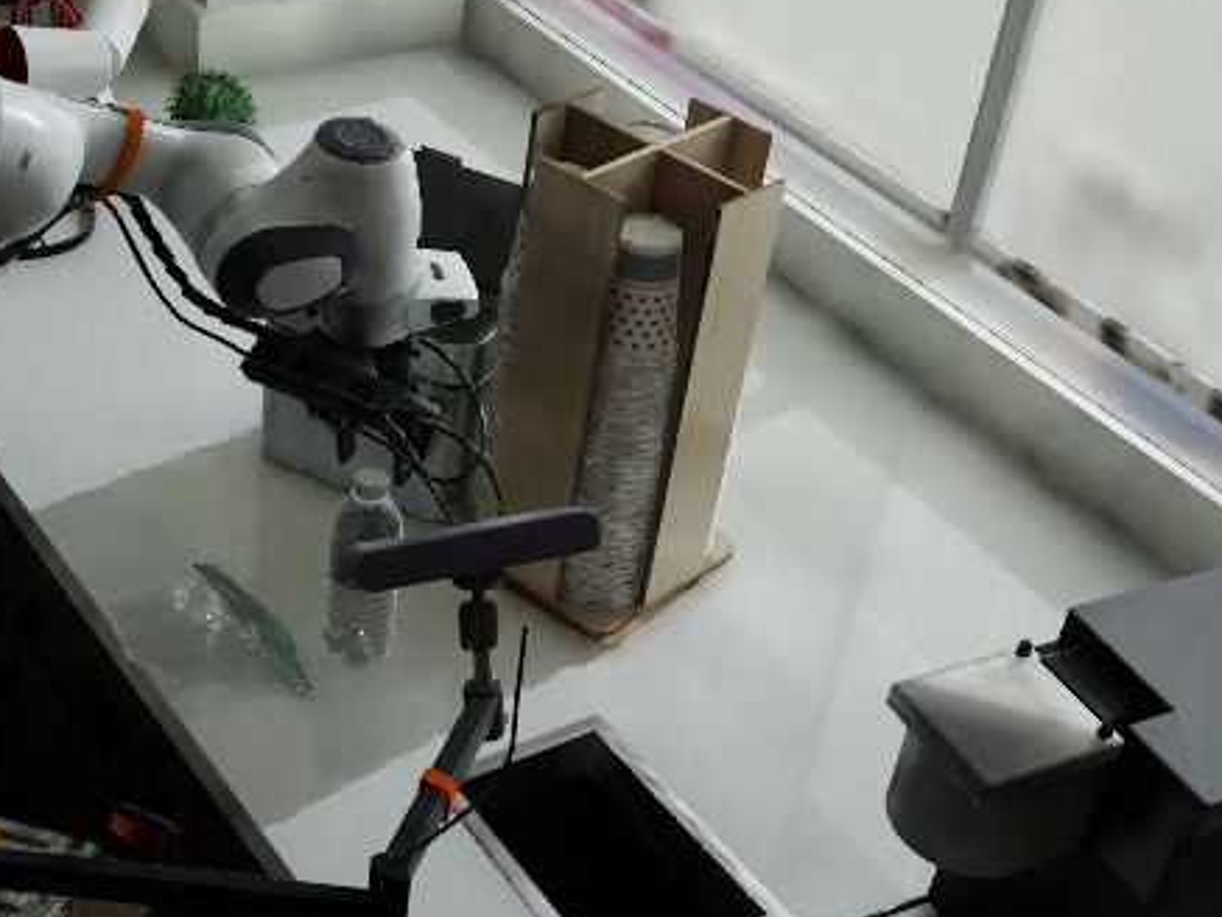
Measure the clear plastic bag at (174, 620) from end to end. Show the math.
Actual size ≈ 16.3 cm
Endpoints: (109, 616), (285, 628)
Size in pixels = √((285 - 109)² + (628 - 616)²) = 176 px
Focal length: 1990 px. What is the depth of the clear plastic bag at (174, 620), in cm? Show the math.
Distance = focal length · actual size / size in pixels = 1990 · 16.3 / 176 = 184.3 cm
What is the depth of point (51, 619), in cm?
201.8
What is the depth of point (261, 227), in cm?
148.1
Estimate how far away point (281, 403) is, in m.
2.050
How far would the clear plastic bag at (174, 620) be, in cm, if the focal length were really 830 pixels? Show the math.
Distance = focal length · actual size / size in pixels = 830 · 16.3 / 176 = 76.9 cm
